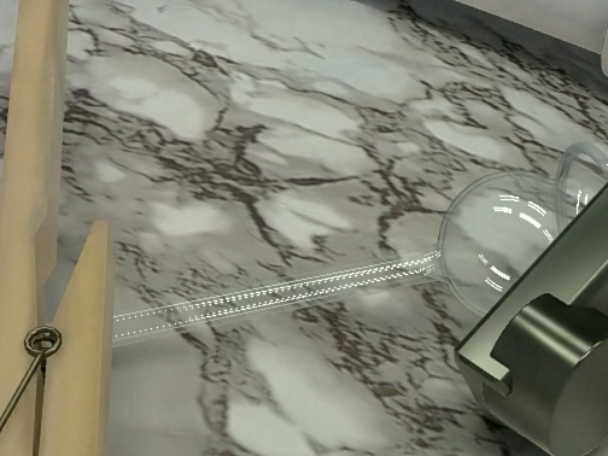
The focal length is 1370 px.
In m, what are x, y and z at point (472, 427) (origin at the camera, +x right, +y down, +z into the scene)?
(0.030, 0.036, 0.246)

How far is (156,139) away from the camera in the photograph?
308 mm

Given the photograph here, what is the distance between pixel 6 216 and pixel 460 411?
0.089m

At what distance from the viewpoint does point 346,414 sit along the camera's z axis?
246 mm

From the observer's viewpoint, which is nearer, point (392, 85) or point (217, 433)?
point (217, 433)

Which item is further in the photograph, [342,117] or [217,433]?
[342,117]

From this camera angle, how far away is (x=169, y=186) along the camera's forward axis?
0.295 m

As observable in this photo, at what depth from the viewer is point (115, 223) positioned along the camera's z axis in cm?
28.4

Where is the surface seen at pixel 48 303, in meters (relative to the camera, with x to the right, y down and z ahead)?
(-0.049, 0.014, 0.263)

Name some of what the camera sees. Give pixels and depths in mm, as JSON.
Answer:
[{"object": "clear utensil", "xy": [494, 216], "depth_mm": 250}]

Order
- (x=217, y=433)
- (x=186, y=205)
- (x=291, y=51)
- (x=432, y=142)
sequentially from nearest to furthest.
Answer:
(x=217, y=433) → (x=186, y=205) → (x=432, y=142) → (x=291, y=51)

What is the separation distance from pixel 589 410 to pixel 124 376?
8.3 cm

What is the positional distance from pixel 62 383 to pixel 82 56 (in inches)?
5.24

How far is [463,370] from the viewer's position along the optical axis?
237mm

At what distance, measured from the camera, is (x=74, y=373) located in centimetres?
22.0

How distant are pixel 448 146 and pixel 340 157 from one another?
0.026 meters

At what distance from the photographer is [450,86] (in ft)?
1.101

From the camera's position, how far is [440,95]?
13.07 inches
